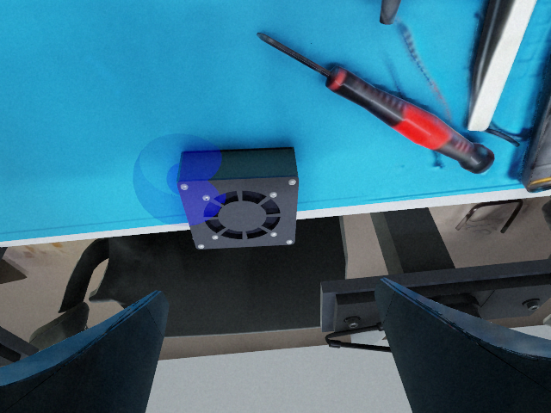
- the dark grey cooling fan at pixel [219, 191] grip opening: 9 centimeters.
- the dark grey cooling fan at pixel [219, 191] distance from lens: 19 centimeters.
